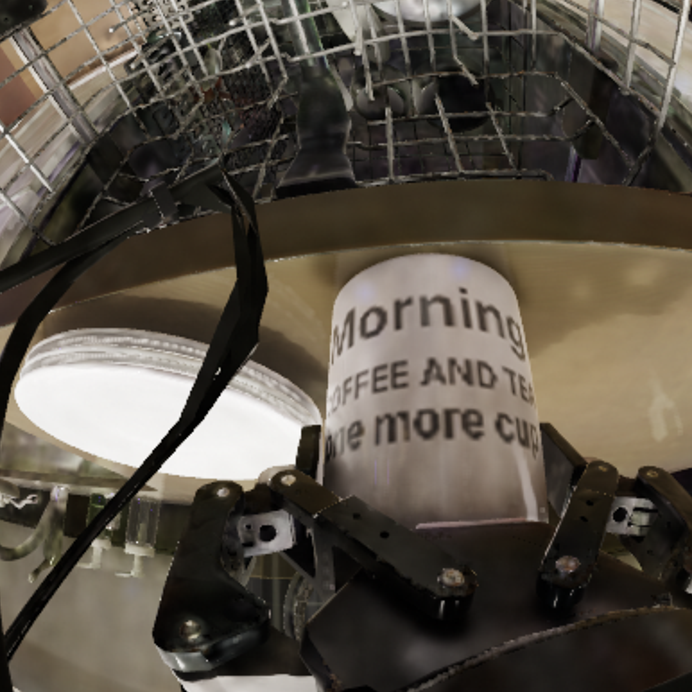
**Give the horizontal offset in the image from the fingertips to the dishwasher rack near (328,122). I need it in inches.**
left by 2.0

**Give the horizontal offset in the image from the fingertips to the spot at pixel (207,481). I need it in inches.**
left by 9.0

**Give the horizontal offset in the image from the fingertips to the spot at pixel (635,190). I need it in inches.**
right by 3.7

**Give the horizontal offset in the image from the fingertips to the spot at pixel (624,461). I need it in inches.**
right by 11.3

**Can you tell how far the spot at pixel (635,190) is from the camera, in inches?**
5.3

